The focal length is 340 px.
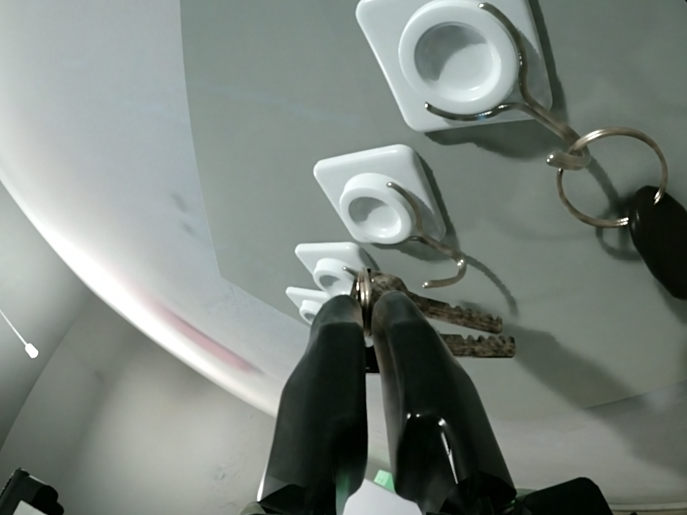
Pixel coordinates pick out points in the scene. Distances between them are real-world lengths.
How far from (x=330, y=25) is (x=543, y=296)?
5.01 inches

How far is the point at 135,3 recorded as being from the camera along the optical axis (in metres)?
0.096

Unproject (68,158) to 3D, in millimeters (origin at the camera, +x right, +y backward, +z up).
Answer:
(-296, -267, 106)

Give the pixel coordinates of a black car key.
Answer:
(668, 258)

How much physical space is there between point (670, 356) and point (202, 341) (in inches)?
31.05

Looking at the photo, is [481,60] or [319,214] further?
[319,214]

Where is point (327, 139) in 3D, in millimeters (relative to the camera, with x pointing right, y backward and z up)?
(-6, -112, 41)

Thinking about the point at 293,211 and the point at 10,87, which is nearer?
the point at 293,211

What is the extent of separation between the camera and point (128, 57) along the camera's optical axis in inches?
4.86

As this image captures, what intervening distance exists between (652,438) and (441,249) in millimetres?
310

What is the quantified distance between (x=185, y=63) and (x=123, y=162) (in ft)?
0.485

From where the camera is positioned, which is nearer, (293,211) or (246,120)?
(246,120)

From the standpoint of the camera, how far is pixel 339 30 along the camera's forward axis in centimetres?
7.8

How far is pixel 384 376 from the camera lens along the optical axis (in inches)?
3.08

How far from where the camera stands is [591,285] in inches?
4.17

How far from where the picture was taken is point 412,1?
0.198 ft

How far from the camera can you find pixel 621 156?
0.067 metres

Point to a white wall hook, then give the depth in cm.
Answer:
(367,183), 10.8 cm

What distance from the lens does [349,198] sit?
0.114 m
